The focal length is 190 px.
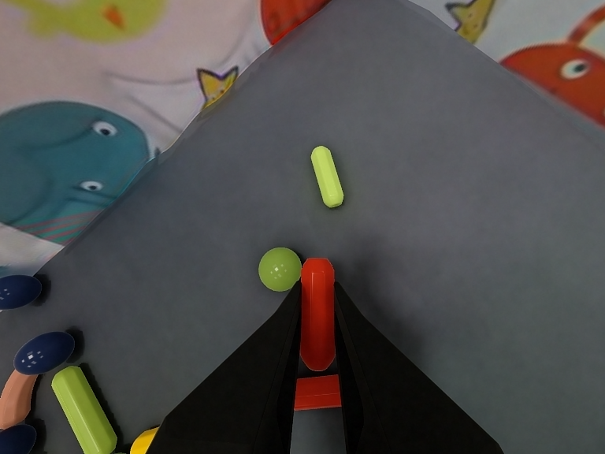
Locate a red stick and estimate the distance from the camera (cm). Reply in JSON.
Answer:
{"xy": [321, 276], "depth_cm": 9.7}

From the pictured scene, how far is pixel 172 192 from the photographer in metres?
0.208

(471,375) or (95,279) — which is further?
(95,279)

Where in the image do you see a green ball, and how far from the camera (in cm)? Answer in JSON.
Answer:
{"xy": [279, 264], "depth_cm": 14.4}

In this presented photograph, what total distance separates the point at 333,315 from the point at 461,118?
0.199 m

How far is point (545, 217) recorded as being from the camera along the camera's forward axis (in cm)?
14.8

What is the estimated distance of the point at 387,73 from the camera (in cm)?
18.5

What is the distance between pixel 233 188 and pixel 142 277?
13.2 cm

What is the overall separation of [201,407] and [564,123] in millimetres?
284

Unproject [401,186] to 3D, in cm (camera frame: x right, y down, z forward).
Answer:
(8.7, -3.6, 16.9)

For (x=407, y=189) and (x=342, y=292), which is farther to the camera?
(x=407, y=189)

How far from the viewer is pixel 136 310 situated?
19.7cm

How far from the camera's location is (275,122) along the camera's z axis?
198 millimetres

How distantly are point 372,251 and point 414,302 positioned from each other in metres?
0.051

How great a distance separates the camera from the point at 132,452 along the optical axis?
0.160m

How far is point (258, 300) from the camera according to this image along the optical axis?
177 mm

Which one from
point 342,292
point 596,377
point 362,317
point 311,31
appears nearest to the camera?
point 362,317

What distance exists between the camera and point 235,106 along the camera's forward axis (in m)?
0.209

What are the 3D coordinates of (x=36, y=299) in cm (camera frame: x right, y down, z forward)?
(-30.3, 8.2, 22.0)
